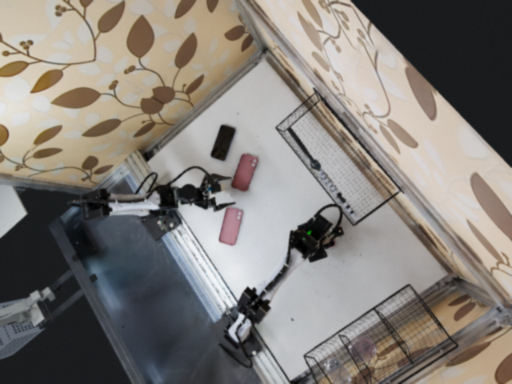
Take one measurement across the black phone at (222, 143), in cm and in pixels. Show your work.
Physical span ≈ 14.6 cm
Edges: (217, 159), (228, 126)
Apparent span = sqrt((228 - 217)^2 + (159 - 126)^2) = 35 px
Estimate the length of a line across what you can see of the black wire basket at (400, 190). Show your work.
Physical span ≈ 16.3 cm
Edges: (315, 177), (359, 139)
Apparent span = sqrt((359 - 315)^2 + (177 - 139)^2) = 58 px
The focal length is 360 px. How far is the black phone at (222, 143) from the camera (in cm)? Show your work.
Depth = focal length * physical span / apparent span = 360 * 14.6 / 35 = 150.2 cm
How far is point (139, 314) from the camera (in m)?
1.555
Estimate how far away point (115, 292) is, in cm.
159.8
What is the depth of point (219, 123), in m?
1.539
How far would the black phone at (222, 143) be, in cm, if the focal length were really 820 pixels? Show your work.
Depth = focal length * physical span / apparent span = 820 * 14.6 / 35 = 342.1 cm
